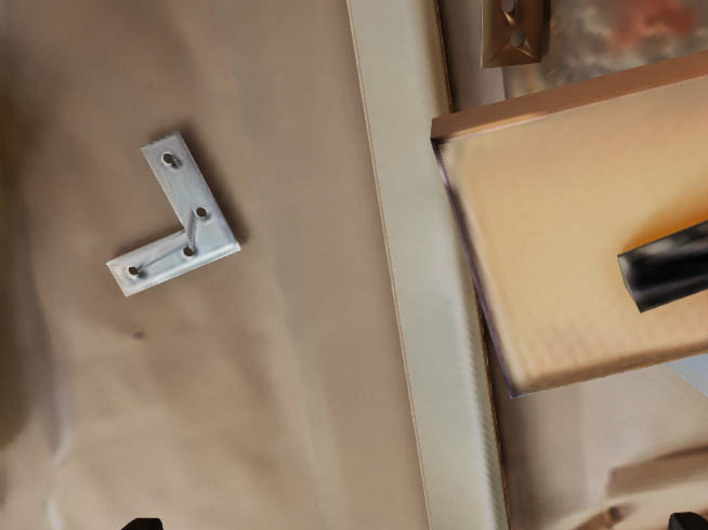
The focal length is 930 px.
Q1. The surface at (x=604, y=121): nearer than 100 millimeters to the end effector's fingertips?
A1. yes

Q2. State the distance between the gripper fingertips and the surface at (x=681, y=65). Report lengths in millimetres. Tell me briefly.
A2. Close to 84 millimeters.

